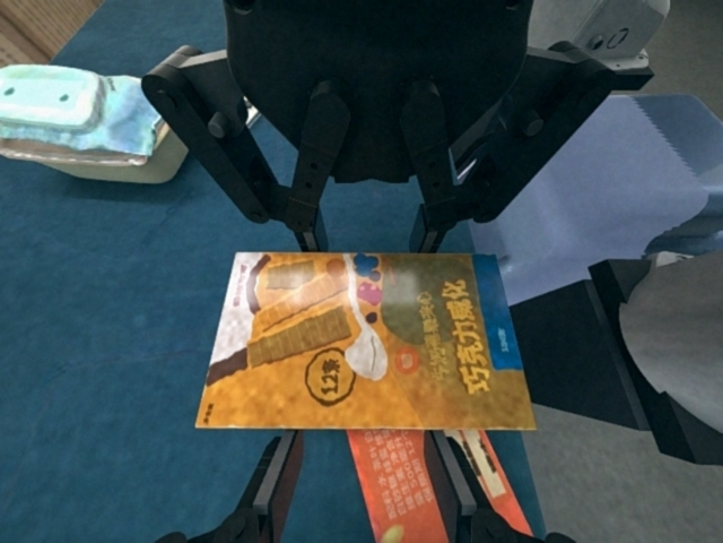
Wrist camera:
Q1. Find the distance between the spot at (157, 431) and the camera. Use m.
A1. 0.190 m

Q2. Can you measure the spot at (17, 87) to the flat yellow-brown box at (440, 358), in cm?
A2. 47.4 cm

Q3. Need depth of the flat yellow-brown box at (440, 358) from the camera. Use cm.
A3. 10.6 cm

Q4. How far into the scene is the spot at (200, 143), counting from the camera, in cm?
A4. 7.6 cm

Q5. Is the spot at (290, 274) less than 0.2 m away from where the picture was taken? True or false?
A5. true

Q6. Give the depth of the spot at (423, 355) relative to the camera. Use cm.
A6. 10.6 cm

